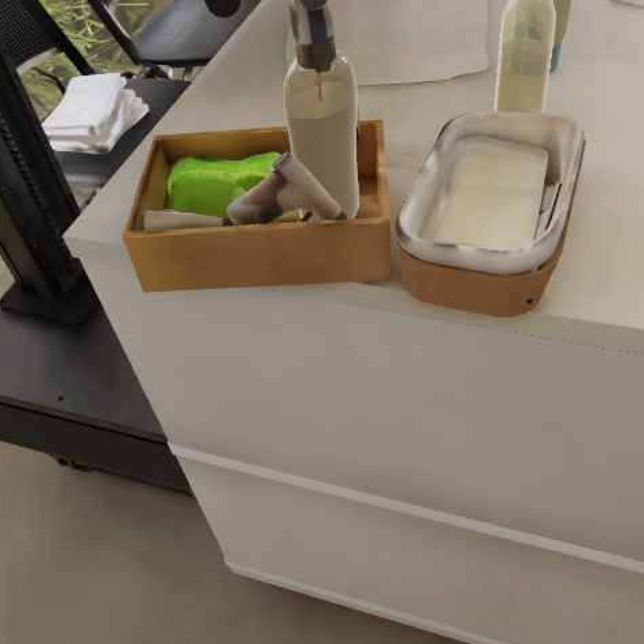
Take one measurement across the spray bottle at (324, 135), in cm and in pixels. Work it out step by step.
Actual size ≈ 6.2 cm
Opposite edges: (289, 139), (359, 133)
Apparent size = √((359 − 289)² + (139 − 133)²) = 70 px
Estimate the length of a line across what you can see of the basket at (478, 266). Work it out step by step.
Actual size ≈ 13.3 cm
Opposite edges: (409, 190), (568, 225)
Apparent size = √((568 − 409)² + (225 − 190)²) = 163 px
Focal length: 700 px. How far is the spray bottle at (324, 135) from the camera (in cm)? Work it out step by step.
Distance = focal length × actual size / apparent size = 700 × 6.2 / 70 = 62.0 cm
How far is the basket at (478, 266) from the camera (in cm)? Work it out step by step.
Distance = focal length × actual size / apparent size = 700 × 13.3 / 163 = 57.1 cm
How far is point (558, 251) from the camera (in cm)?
54.4
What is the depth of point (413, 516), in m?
0.93
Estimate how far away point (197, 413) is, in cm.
90.7
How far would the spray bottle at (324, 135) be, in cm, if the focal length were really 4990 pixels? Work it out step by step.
Distance = focal length × actual size / apparent size = 4990 × 6.2 / 70 = 442.0 cm
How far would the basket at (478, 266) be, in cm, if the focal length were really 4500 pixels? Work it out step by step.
Distance = focal length × actual size / apparent size = 4500 × 13.3 / 163 = 367.2 cm
